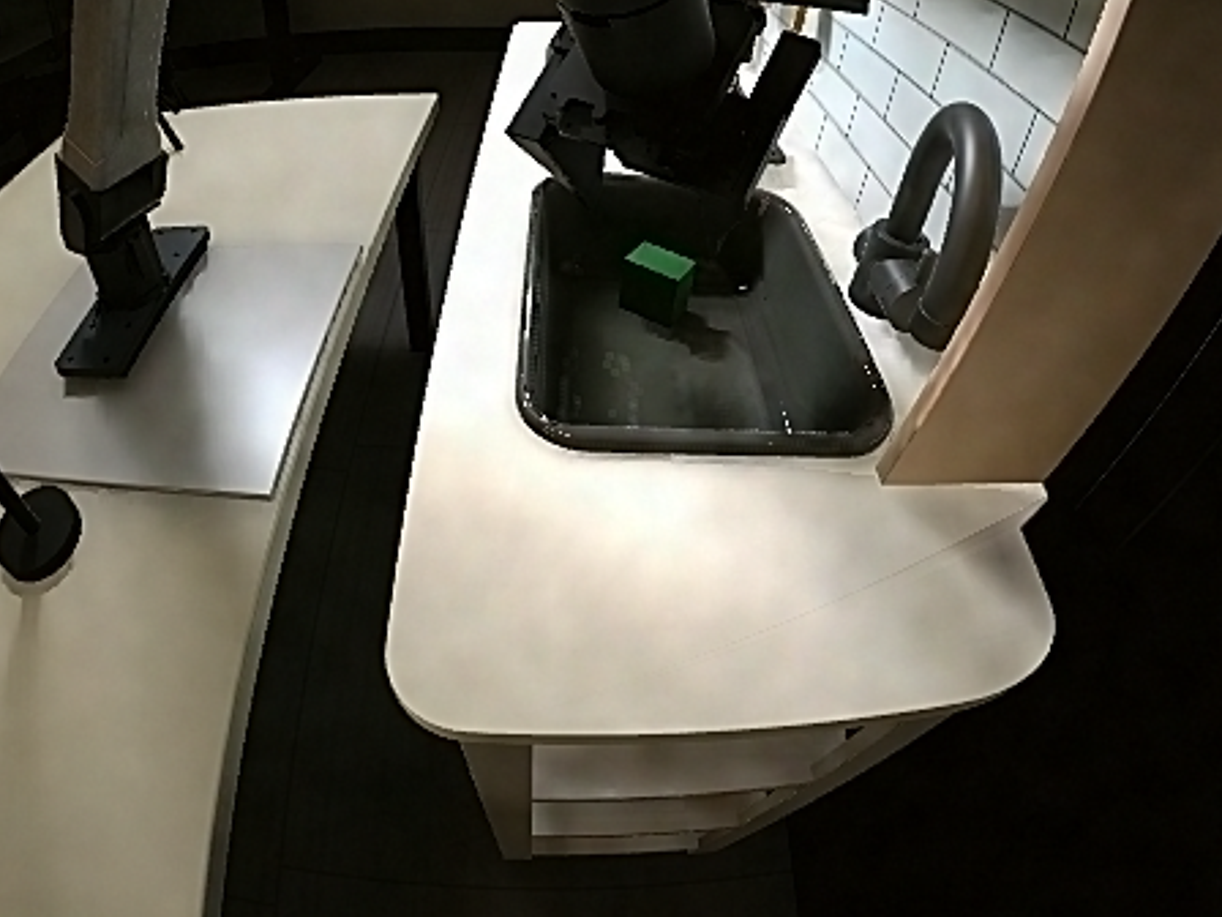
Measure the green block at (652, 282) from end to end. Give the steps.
Physical span ~ 4.5 cm
Endpoints: (622, 270), (688, 297)
Span in pixels = sqrt((688 - 622)**2 + (297 - 270)**2) = 71 px
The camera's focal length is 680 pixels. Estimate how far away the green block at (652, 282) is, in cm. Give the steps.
Distance = focal length * physical span / span in pixels = 680 * 4.5 / 71 = 43.1 cm
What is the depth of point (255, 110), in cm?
80.7
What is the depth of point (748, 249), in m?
0.459
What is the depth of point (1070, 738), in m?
0.705
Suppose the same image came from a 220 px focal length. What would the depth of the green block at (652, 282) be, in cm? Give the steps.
Distance = focal length * physical span / span in pixels = 220 * 4.5 / 71 = 13.9 cm
